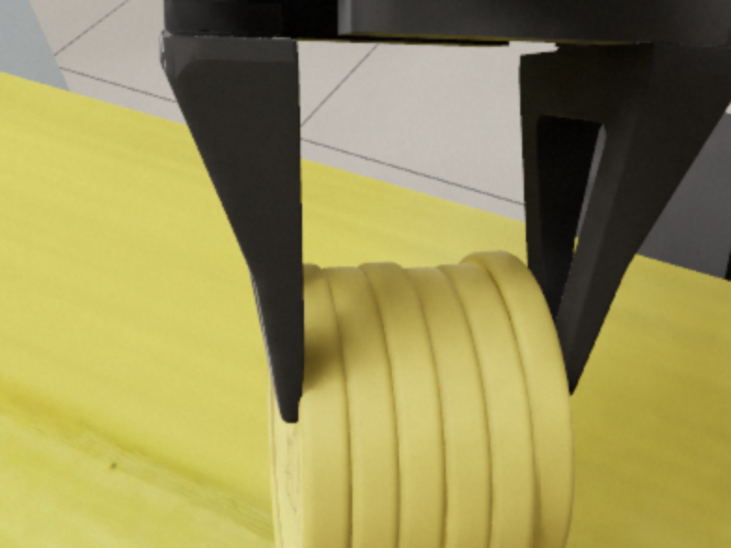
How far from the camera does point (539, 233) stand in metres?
0.203

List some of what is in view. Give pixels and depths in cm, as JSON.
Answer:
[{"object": "wooden coaster", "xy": [373, 427], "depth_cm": 18.0}]

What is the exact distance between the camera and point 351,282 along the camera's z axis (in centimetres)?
20.2

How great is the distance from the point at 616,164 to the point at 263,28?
0.223 feet

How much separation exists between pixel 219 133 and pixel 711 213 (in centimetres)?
102.8

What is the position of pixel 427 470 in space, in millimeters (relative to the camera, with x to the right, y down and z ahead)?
(12, 38, 181)

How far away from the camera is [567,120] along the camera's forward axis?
0.206 m

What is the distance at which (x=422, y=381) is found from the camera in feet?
0.603

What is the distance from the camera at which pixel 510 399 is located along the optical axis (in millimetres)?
185

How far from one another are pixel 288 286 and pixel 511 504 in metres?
0.063

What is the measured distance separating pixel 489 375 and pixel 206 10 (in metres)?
0.088

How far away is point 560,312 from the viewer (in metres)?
0.191

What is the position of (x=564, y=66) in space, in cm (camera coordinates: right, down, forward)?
(4.2, -4.4, 19.1)

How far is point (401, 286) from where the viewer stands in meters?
0.200

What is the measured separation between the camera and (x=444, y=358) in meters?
0.187
